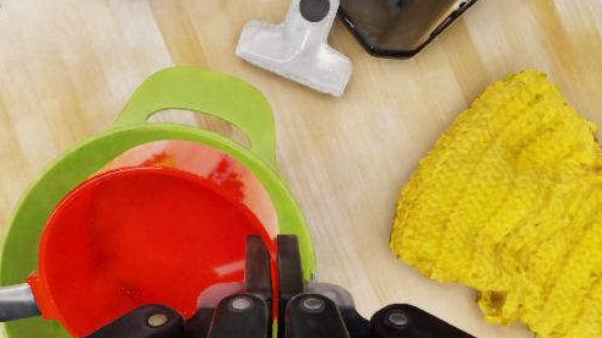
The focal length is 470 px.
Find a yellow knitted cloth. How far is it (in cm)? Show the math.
Location: (529, 203)
Edges: (475, 303), (595, 138)
Size in the image = sqrt((595 - 475)**2 + (303 - 138)**2) = 204 px
Actual size ~ 15.3 cm
Distance = focal length * actual size / size in the image = 470 * 15.3 / 204 = 35.2 cm
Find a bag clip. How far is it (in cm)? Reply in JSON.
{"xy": [291, 50], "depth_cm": 35.1}
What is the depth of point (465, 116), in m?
0.360
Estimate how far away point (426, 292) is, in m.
0.376
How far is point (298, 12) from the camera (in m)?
0.340
